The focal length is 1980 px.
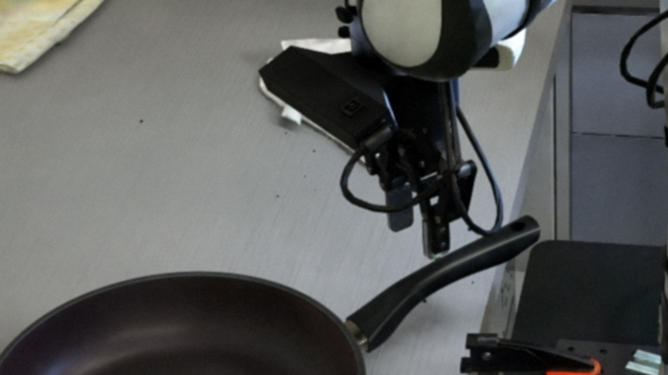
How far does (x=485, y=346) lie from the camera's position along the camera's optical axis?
1551mm

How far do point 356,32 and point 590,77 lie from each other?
0.882m

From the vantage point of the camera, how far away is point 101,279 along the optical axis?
1.808 m

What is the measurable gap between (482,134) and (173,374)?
0.456m

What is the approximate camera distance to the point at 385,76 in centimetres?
148.7

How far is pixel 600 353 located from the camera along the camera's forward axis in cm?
158.9

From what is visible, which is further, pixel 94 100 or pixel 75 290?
pixel 94 100

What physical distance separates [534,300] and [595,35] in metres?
0.687

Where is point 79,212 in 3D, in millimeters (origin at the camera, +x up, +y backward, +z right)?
(-24, -1902, -246)

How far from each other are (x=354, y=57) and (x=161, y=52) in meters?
0.677

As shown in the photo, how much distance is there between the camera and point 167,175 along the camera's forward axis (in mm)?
1946

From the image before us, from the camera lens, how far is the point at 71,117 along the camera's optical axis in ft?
6.726

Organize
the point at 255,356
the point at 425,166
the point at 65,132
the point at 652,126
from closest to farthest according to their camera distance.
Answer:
1. the point at 425,166
2. the point at 255,356
3. the point at 65,132
4. the point at 652,126

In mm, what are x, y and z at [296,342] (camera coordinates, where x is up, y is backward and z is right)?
(-132, -1679, -32)

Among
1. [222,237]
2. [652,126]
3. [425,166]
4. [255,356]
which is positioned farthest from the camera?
[652,126]

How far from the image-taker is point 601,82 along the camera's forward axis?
2323mm

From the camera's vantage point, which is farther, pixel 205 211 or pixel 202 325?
pixel 205 211

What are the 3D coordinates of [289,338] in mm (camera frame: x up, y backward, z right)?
(-129, -1684, -38)

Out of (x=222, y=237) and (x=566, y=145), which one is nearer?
(x=222, y=237)

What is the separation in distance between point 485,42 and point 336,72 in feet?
0.583

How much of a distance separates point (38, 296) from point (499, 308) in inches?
23.87

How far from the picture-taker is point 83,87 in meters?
2.099

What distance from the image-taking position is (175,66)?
2122 mm
